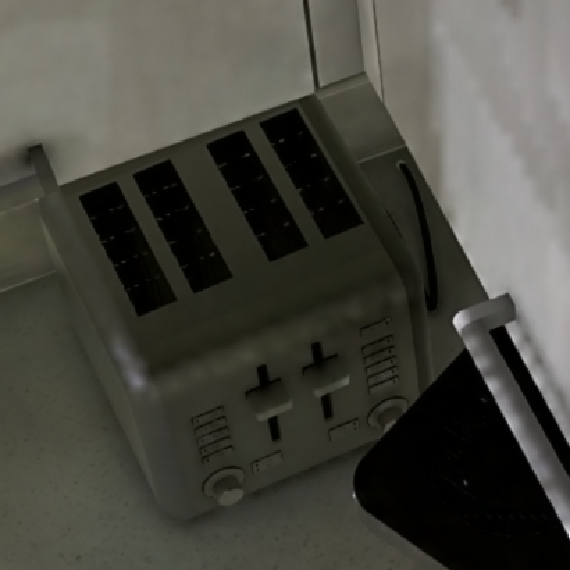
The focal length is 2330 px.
i need the depth for the point at (52, 0)
Answer in a sentence.
Answer:
It's roughly 1.42 m from the lens.
What's the camera's distance to the point at (490, 139)? Tell me briefly.
Answer:
Roughly 1.31 m.
please estimate depth for the point at (421, 316)
Tell me briefly.
Answer:
Roughly 1.87 m.
